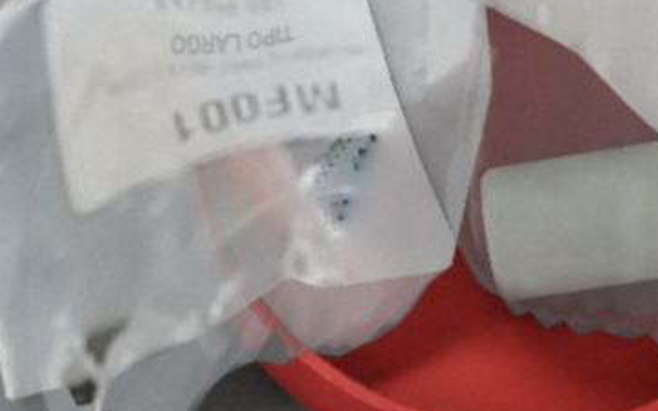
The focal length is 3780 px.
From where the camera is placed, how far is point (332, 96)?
508 mm

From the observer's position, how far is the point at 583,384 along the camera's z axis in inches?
20.40

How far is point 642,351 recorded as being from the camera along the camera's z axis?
1.708ft

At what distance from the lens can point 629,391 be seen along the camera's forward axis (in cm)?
51.8

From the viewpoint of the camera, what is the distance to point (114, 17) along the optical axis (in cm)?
51.1

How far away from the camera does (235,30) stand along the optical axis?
0.514 meters

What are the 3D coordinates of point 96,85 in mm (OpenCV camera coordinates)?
(-31, -16, 507)

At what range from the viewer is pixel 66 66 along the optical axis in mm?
508

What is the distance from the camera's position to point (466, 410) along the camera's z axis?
51.5 cm

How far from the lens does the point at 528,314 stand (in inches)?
20.54

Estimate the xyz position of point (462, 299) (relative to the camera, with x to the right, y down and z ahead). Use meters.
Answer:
(0.018, 0.013, 0.522)

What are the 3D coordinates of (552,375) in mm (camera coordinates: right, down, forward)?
(31, 23, 518)
